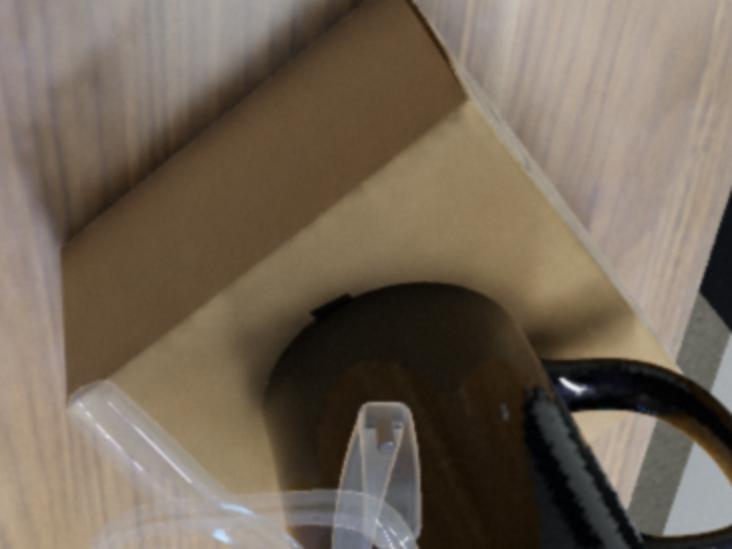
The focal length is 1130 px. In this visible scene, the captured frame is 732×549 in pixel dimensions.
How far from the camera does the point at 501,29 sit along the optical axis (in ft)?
1.321

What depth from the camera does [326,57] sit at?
14.72 inches

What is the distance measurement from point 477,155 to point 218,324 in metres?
0.091

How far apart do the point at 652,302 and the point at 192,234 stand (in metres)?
0.230

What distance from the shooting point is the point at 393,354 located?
0.317 meters

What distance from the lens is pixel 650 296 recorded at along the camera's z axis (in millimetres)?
496

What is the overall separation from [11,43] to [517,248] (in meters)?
0.175

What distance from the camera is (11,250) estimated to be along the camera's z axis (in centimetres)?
40.7

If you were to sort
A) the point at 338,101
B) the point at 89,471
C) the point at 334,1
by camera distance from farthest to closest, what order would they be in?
the point at 89,471, the point at 334,1, the point at 338,101

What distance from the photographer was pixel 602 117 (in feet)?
1.428

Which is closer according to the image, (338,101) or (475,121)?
(475,121)

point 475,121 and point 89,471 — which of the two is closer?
point 475,121

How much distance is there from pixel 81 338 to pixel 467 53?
16.8cm

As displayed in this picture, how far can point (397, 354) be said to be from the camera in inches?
12.46

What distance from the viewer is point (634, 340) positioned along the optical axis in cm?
38.4

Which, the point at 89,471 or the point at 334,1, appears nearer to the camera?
the point at 334,1

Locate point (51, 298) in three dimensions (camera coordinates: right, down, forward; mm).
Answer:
(-118, 9, 423)

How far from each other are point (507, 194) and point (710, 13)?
0.141m

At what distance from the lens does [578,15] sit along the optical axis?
0.407m

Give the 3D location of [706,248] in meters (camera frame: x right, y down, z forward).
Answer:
(0.146, -0.011, 0.488)

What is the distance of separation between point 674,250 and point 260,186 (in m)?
0.211

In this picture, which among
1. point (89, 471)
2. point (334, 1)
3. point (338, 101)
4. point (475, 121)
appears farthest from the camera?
point (89, 471)

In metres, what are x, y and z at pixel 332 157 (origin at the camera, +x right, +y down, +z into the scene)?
(-0.010, -0.035, 0.336)
